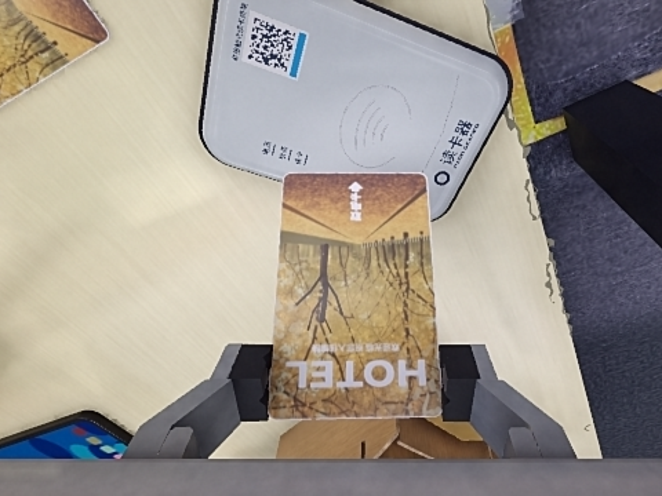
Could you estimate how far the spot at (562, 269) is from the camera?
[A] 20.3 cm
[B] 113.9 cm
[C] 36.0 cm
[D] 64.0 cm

B

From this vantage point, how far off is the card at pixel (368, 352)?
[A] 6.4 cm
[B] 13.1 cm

B

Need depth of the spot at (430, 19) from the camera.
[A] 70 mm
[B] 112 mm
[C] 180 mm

C

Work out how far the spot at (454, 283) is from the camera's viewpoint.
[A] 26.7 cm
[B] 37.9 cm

A

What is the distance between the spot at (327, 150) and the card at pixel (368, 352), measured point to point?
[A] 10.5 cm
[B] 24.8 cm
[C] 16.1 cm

A

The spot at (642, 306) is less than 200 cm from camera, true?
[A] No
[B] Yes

B

